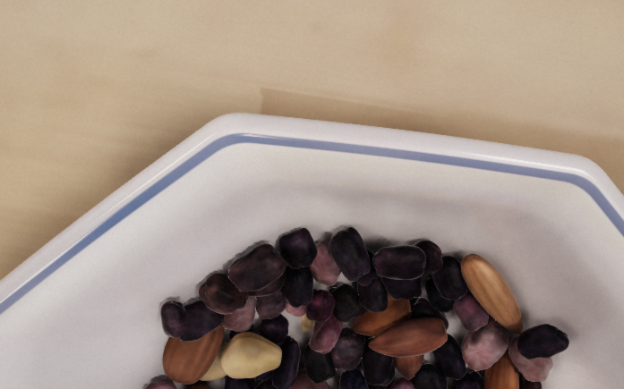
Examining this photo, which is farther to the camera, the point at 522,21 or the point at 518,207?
the point at 522,21

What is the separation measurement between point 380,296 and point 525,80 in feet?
0.22

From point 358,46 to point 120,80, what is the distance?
0.06 meters

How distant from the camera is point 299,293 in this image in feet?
0.47

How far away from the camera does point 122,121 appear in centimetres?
15.3

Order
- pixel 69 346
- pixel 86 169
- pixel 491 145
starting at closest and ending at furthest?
pixel 491 145
pixel 69 346
pixel 86 169

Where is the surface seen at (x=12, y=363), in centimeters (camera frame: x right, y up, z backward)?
(-5.9, -3.4, -12.6)

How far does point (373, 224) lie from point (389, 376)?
0.05m

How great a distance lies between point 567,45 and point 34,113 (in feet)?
0.45

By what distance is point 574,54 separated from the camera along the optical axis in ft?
0.45

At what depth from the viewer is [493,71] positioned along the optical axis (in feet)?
0.46

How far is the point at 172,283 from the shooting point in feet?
0.45

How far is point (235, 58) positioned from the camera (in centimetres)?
14.5

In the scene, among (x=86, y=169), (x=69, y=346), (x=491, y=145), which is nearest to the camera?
(x=491, y=145)

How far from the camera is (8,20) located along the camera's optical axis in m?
0.15

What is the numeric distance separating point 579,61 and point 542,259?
0.175ft

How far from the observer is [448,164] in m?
0.10

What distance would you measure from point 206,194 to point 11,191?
8.0cm

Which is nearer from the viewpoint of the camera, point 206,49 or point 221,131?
point 221,131

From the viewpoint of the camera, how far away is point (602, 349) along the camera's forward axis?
132 millimetres

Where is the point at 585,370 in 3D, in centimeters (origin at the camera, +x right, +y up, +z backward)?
(7.0, -4.5, -14.3)

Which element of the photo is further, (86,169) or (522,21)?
(86,169)

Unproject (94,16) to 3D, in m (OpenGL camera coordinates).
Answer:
(-0.052, 0.044, -0.145)
